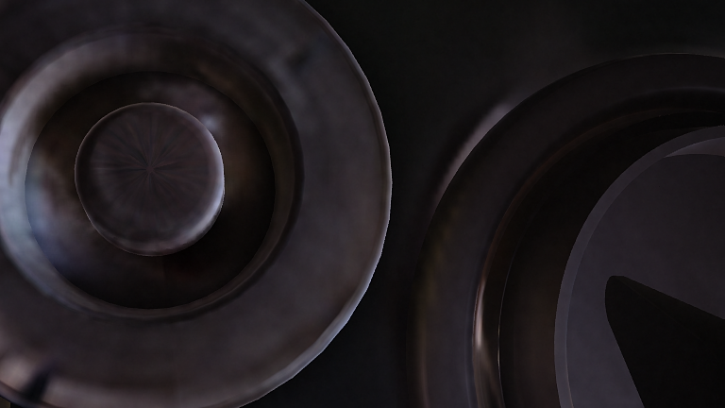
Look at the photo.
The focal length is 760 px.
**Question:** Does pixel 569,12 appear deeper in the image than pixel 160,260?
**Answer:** Yes

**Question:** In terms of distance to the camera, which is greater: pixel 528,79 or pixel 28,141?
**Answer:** Pixel 528,79 is farther.

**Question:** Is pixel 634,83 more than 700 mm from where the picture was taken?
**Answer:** No

